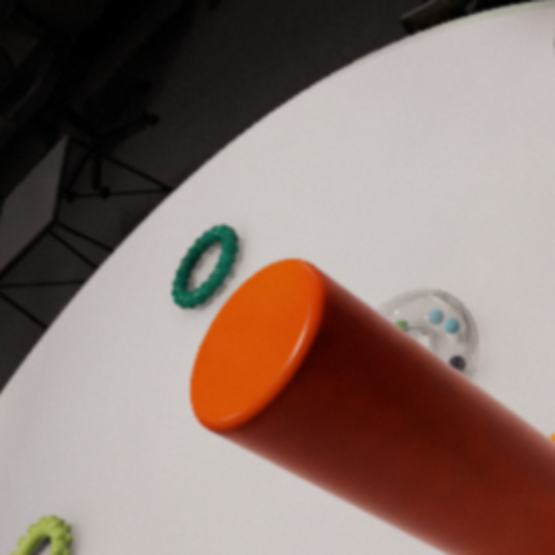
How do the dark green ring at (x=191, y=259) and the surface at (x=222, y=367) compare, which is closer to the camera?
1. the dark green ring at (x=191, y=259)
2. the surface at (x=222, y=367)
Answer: 2
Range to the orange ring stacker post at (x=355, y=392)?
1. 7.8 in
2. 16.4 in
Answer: 1
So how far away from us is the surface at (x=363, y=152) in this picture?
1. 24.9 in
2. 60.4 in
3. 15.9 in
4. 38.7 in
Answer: 1
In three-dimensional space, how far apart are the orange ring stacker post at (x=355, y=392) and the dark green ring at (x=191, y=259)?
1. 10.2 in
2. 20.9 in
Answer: 2
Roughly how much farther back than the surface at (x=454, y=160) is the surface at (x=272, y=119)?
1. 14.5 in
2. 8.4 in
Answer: 2
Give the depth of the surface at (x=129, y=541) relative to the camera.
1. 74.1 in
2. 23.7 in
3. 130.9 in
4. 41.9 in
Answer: 2
